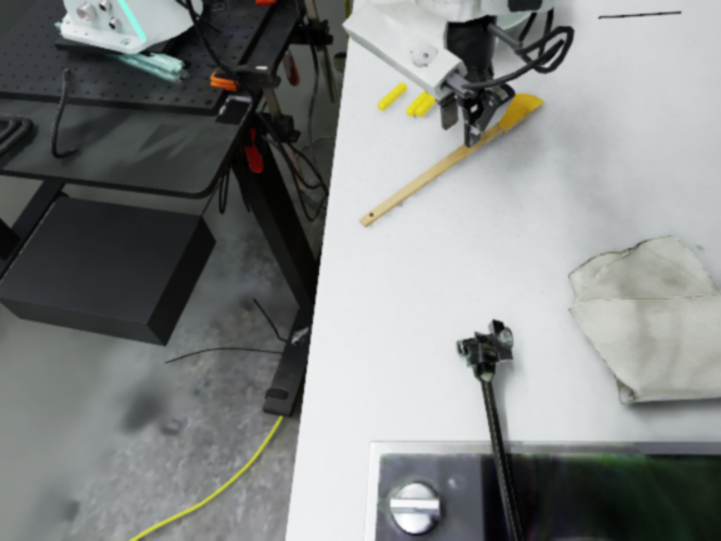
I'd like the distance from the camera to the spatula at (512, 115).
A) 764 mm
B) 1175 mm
A)

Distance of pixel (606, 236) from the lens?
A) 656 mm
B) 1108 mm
A)

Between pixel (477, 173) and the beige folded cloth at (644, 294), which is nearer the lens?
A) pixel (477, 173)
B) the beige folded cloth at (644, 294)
B)

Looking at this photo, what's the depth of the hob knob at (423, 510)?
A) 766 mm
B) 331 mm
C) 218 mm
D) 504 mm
D)

